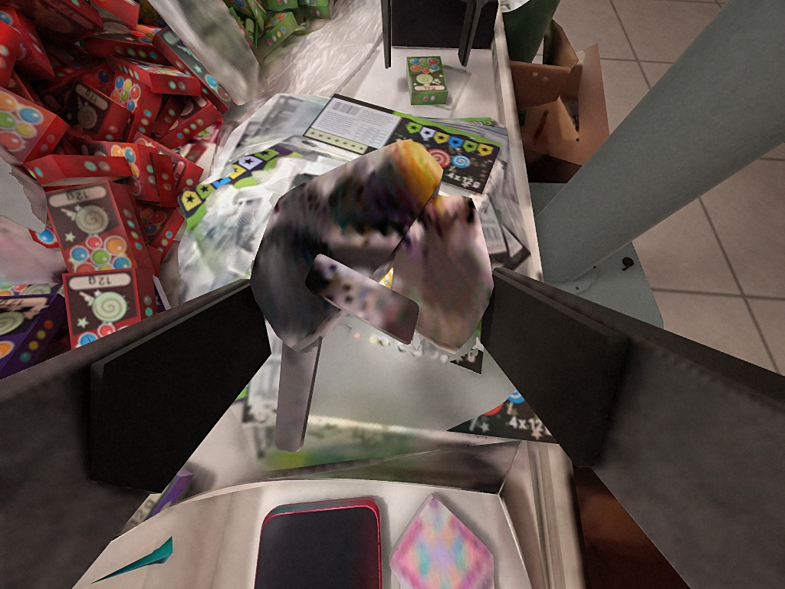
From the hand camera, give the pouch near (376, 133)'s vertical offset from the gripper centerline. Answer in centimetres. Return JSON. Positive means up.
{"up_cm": 11.4}
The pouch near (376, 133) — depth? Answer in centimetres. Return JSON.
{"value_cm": 26.0}
